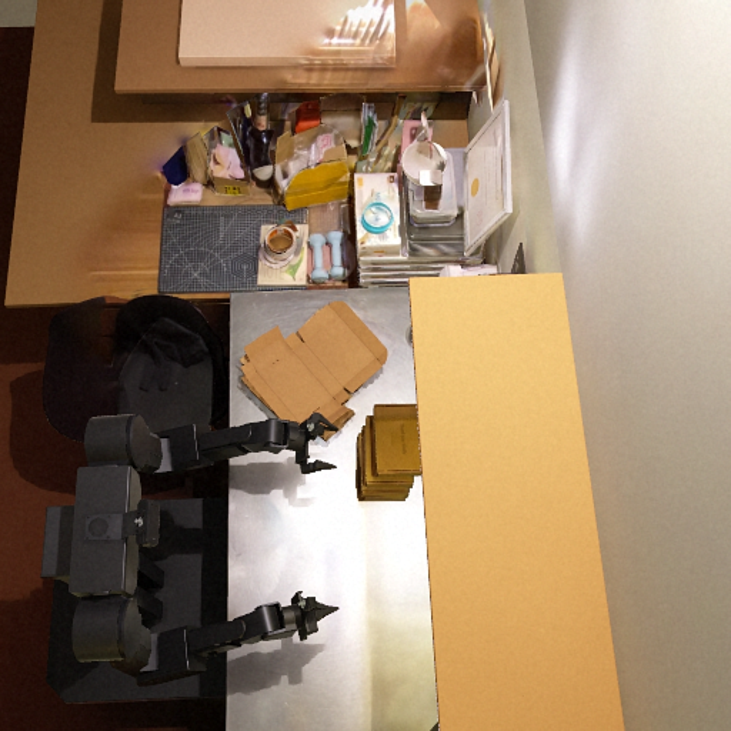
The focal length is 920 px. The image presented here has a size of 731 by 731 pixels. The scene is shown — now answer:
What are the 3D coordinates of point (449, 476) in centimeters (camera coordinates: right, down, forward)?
(15.5, 20.5, 169.6)

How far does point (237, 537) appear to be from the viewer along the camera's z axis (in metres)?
2.427

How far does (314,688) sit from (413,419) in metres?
0.721

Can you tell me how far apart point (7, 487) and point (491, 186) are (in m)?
2.010

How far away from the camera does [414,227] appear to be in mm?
2476

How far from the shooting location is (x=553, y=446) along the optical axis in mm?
1721

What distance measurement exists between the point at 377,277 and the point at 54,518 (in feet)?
3.754

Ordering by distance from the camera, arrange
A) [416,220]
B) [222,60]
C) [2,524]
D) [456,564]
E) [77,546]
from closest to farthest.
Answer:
[456,564]
[77,546]
[416,220]
[222,60]
[2,524]

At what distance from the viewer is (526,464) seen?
170.7cm

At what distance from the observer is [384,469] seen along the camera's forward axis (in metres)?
2.328

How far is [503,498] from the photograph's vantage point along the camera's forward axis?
168.2 cm

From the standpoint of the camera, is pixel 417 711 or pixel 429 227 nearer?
pixel 417 711

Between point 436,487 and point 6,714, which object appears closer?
point 436,487

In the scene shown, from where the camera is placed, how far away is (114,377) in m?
2.878

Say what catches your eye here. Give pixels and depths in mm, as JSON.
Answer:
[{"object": "flattened brown cardboard box", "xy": [331, 364], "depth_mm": 2573}, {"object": "dark cutting mat", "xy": [216, 259], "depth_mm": 2815}]

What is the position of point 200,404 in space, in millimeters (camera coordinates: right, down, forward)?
(-505, 120, 2805)

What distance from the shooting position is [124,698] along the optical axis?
2740mm

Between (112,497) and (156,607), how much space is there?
3.109 feet
